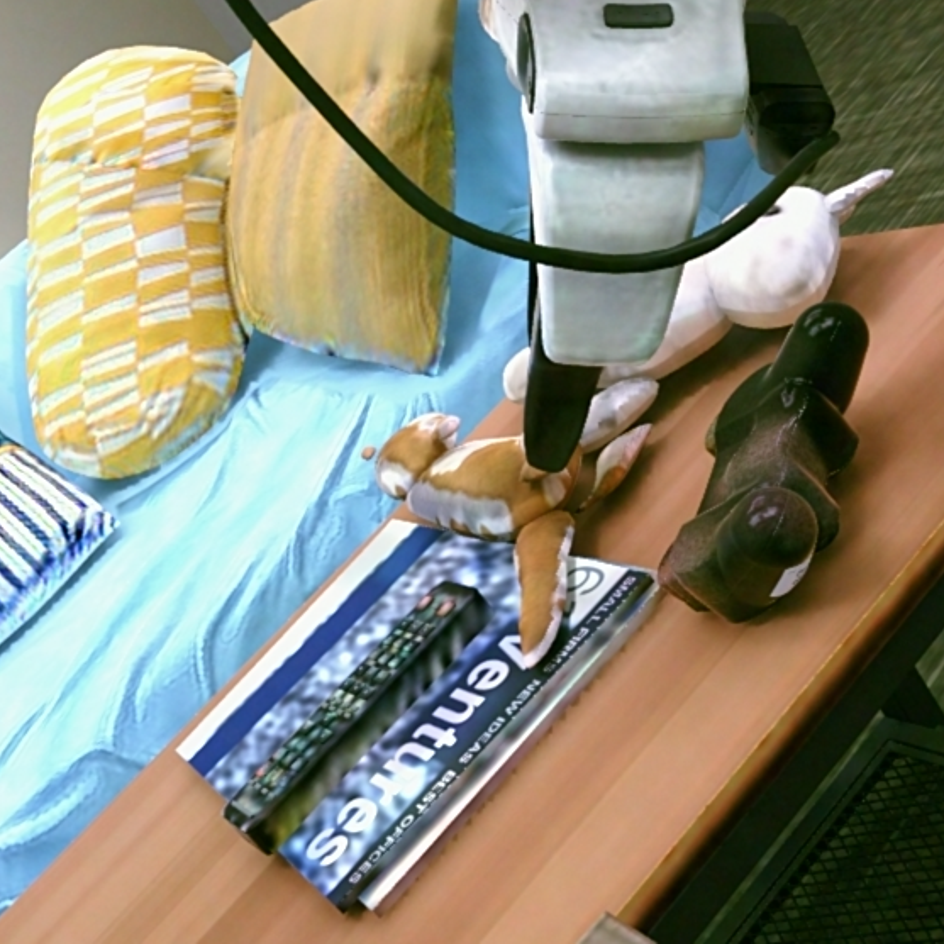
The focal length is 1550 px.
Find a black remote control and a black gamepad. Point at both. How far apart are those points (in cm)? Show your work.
Black remote control: at (294, 768), depth ≈ 75.0 cm
Black gamepad: at (821, 363), depth ≈ 68.2 cm
Offset in the image plane ≈ 30.3 cm
Depth offset = 75.0 - 68.2 = 6.8 cm
Straight-line distance = sqrt(offset in the image plane^2 + depth offset^2) = sqrt(30.3^2 + 6.8^2) = 31.1 cm
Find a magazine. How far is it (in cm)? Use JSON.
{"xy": [483, 778], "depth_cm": 68.0}
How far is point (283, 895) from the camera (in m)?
0.727
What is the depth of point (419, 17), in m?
1.250
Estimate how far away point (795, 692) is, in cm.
59.7
